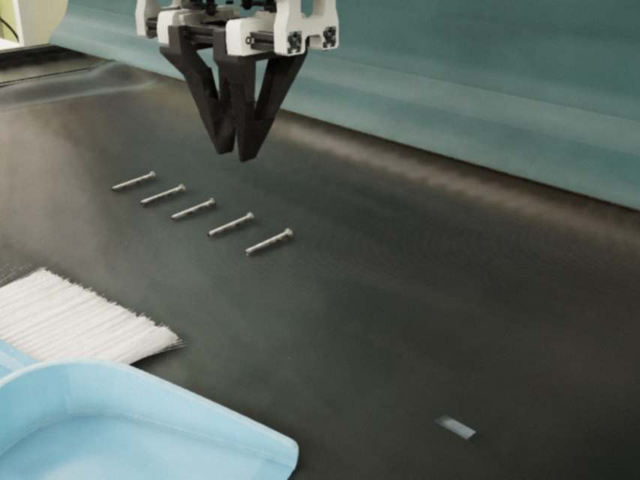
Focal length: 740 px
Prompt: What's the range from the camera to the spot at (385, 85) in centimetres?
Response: 70.9 centimeters.

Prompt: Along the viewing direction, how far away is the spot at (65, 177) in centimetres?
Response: 63.8 centimeters.

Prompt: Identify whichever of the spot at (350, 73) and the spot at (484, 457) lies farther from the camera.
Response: The spot at (350, 73).

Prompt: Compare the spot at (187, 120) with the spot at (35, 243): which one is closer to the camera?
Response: The spot at (35, 243).

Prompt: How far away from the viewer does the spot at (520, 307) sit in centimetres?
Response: 45.7 centimeters.

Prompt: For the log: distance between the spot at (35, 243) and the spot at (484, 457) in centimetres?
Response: 34.5 centimeters.

